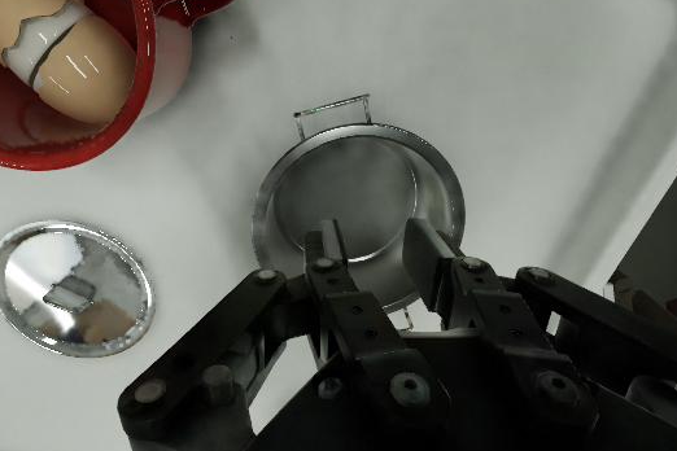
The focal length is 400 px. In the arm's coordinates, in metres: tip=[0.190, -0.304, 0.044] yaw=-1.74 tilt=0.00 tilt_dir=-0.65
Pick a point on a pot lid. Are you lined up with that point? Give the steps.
Pot lid: pixel (113, 307)
Going straight down, the gripper lands at: (350, 193)
Gap right in the image ≈ -0.147 m
Gap up in the image ≈ -0.077 m
Image right, in the arm's axes = (cos(yaw), sin(yaw)) = (cos(-1.74), sin(-1.74)) = (-0.168, -0.986)
Image up, in the arm's axes = (-sin(yaw), cos(yaw)) = (0.986, -0.168)
Move = gap right × image right + gap up × image up = -0.147 × (-0.168, -0.986) + (-0.077) × (0.986, -0.168) = (-0.051, 0.158) m
Target = tip + move = (0.190, -0.304) + (-0.051, 0.158) = (0.139, -0.146) m
Length of the move = √((-0.051)² + 0.158²) = 0.166 m
Lined up (within 0.02 m)? 0.166 ≥ 0.02, so no
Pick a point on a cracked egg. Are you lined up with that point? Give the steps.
Cracked egg: pixel (81, 44)
Going straight down, the gripper lands at: (350, 193)
Gap right in the image ≈ -0.116 m
Gap up in the image ≈ 0.074 m
Image right, in the arm's axes = (cos(yaw), sin(yaw)) = (cos(-1.74), sin(-1.74)) = (-0.168, -0.986)
Image up, in the arm's axes = (-sin(yaw), cos(yaw)) = (0.986, -0.168)
Move = gap right × image right + gap up × image up = -0.116 × (-0.168, -0.986) + 0.074 × (0.986, -0.168) = (0.092, 0.102) m
Target = tip + move = (0.190, -0.304) + (0.092, 0.102) = (0.282, -0.202) m
Length of the move = √(0.092² + 0.102²) = 0.137 m
Lined up (within 0.02 m)? 0.137 ≥ 0.02, so no
